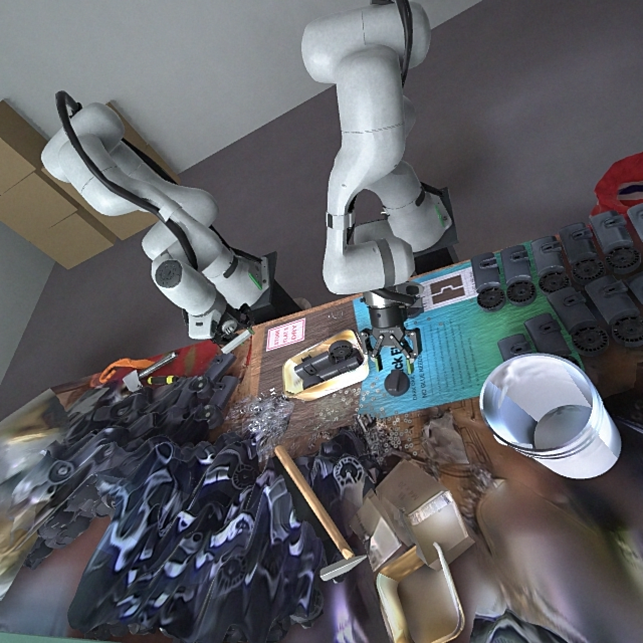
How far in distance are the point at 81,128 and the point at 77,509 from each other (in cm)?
101.7

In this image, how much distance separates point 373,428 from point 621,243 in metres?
0.679

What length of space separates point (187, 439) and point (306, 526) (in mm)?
506

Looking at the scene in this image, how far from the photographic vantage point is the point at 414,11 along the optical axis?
2.519 feet

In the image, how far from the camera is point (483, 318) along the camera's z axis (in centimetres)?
111.4

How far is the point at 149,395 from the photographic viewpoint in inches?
61.33

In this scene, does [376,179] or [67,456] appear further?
[67,456]

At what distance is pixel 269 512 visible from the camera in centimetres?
99.8

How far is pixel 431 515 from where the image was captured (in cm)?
83.3

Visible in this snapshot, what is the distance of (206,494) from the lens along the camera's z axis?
1151 millimetres

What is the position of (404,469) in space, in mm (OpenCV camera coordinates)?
(172, 307, 976)

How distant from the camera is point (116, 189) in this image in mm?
1041

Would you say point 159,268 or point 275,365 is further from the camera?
point 275,365

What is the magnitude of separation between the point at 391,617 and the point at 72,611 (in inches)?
32.31

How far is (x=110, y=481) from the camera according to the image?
1.184 m

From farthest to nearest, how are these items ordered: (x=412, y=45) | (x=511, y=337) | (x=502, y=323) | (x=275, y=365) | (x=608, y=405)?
(x=275, y=365)
(x=502, y=323)
(x=511, y=337)
(x=608, y=405)
(x=412, y=45)

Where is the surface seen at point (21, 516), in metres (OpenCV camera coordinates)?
(-0.839, 0.547, 1.317)
